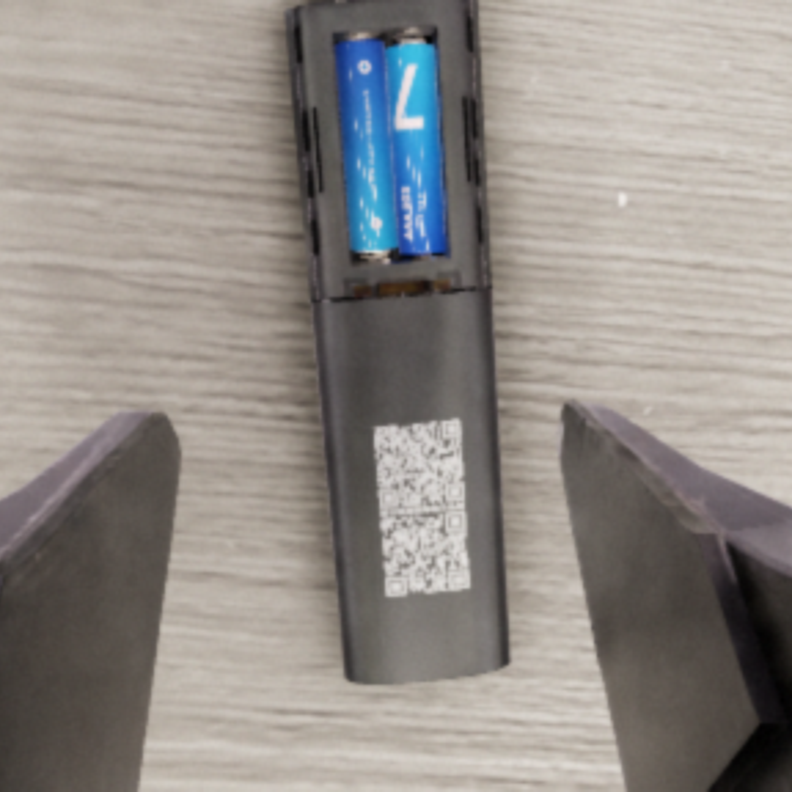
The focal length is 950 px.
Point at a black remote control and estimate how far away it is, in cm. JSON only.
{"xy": [394, 611], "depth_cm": 21.7}
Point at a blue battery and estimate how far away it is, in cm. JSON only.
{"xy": [372, 199], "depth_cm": 19.9}
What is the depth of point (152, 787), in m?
0.24
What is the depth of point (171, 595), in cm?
22.8
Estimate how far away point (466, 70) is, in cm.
19.7
